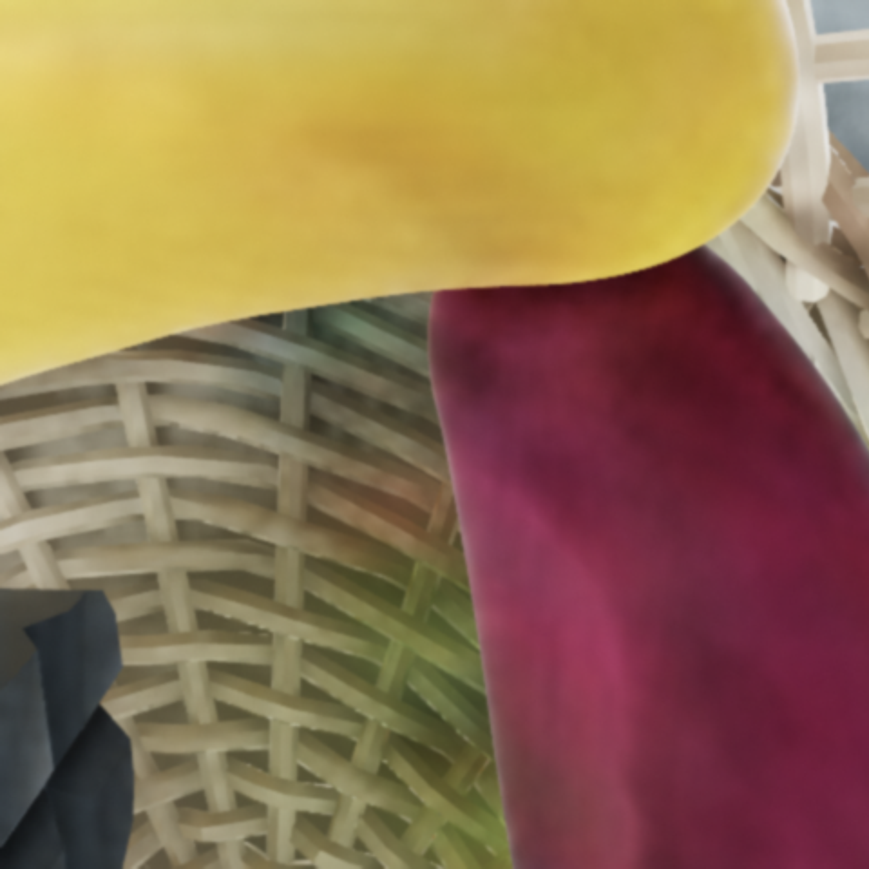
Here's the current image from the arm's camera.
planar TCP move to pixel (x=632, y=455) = right by 3 mm, up by 7 mm
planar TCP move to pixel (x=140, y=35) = left by 26 mm, up by 37 mm
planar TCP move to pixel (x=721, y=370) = right by 9 mm, up by 13 mm
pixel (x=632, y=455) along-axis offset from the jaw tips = 23 mm
